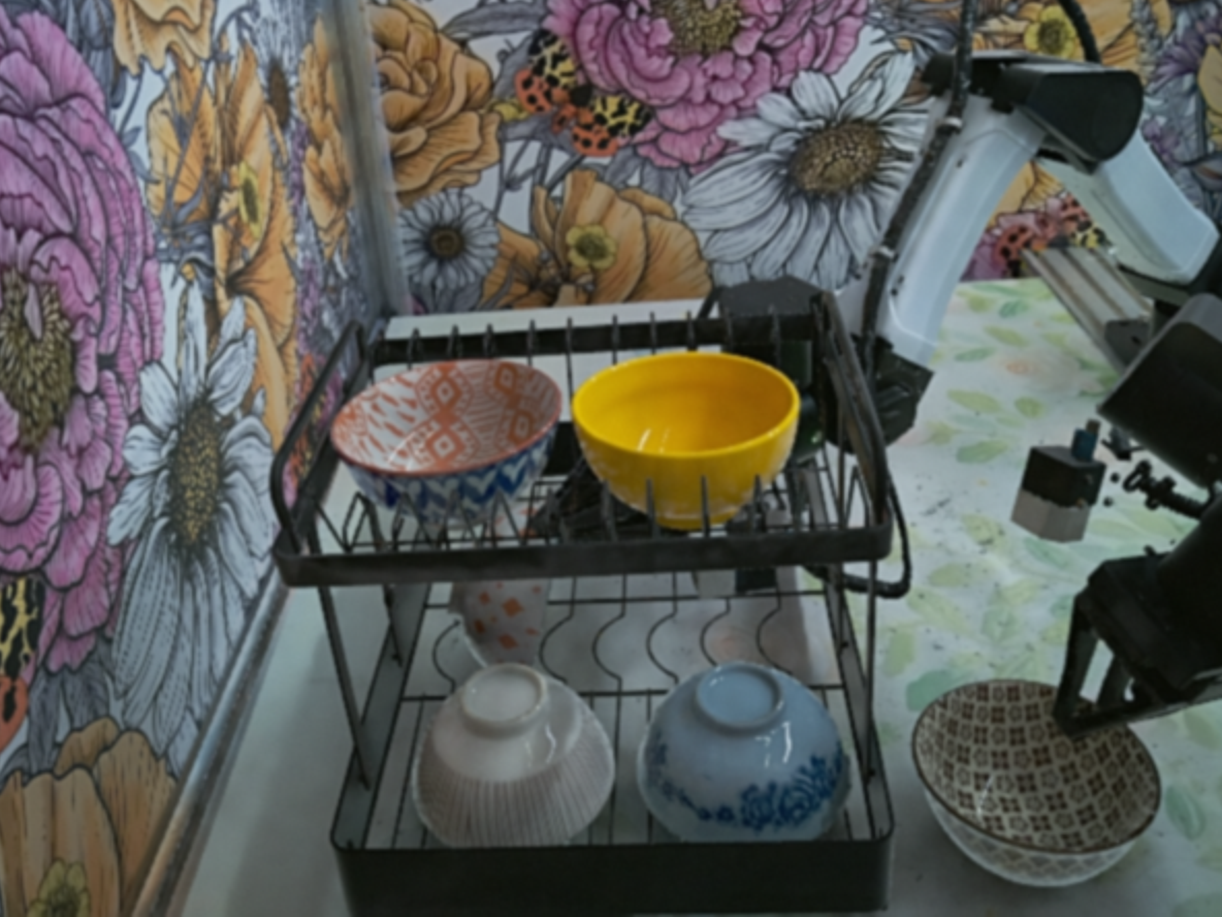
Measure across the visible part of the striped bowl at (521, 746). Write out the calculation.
Physical size ~ 10.9 cm
Opposite edges: (416, 754), (613, 754)
Size in the image = 613 - 416 = 197 px
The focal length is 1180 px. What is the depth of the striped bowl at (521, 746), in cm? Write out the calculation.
Depth = focal length * physical size / size in the image = 1180 * 10.9 / 197 = 65.3 cm
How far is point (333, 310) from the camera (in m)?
1.20
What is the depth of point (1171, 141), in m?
1.29
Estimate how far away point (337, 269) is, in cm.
122.8
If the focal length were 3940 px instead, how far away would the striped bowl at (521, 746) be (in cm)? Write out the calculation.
Depth = focal length * physical size / size in the image = 3940 * 10.9 / 197 = 218.0 cm
